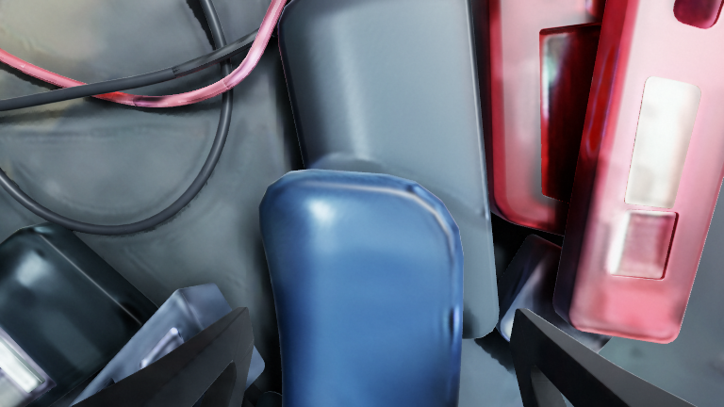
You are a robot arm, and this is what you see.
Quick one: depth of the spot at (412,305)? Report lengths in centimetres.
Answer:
11.4
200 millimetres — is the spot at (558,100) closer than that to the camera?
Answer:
Yes.
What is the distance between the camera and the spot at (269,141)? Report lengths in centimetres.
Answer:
14.2
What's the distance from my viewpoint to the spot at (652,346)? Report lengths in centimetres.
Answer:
15.1
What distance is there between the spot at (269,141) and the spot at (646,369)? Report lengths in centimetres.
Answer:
16.7
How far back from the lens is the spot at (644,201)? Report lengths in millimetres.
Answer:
106
